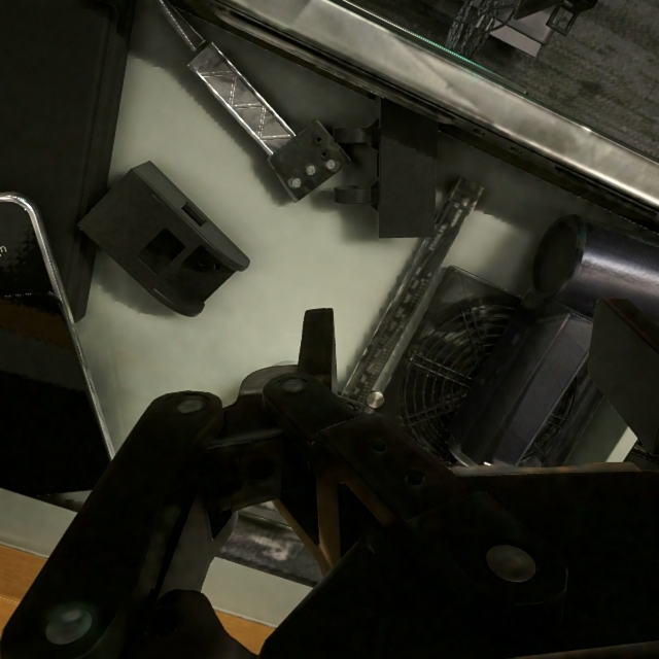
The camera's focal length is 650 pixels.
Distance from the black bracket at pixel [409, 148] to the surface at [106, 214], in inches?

6.5 inches

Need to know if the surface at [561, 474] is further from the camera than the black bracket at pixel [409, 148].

No

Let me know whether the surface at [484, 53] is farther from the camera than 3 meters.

No

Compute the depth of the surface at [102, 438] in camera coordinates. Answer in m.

0.407 meters

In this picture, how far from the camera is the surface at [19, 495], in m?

0.356 meters

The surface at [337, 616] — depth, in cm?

7.5 centimeters

